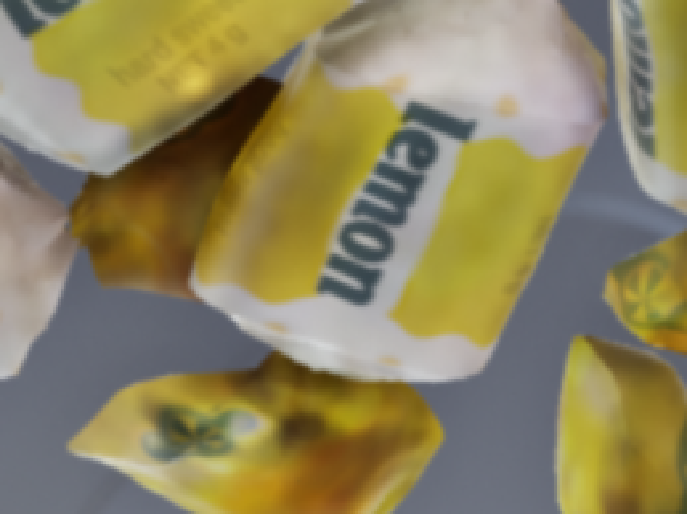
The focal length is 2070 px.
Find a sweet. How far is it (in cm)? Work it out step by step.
Pixel: (409, 147)
Edge pixels: (270, 105), (543, 244)
Apparent size = √((543 - 270)² + (244 - 105)²) = 306 px
Physical size ≈ 1.6 cm
Distance = focal length × physical size / apparent size = 2070 × 1.6 / 306 = 10.8 cm
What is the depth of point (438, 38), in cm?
10.2
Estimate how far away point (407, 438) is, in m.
0.126
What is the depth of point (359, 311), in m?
0.110
